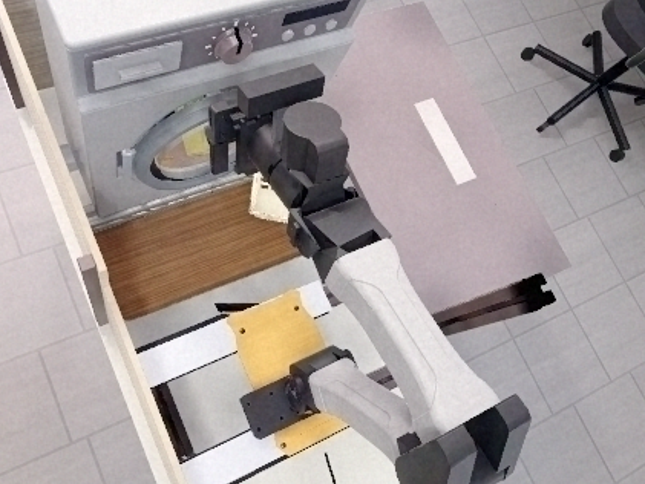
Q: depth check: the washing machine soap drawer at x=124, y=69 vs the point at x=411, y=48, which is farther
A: the point at x=411, y=48
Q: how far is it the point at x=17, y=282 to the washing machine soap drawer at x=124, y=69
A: 4 feet
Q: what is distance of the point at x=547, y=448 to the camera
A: 7 feet
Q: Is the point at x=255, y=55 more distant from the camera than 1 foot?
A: yes
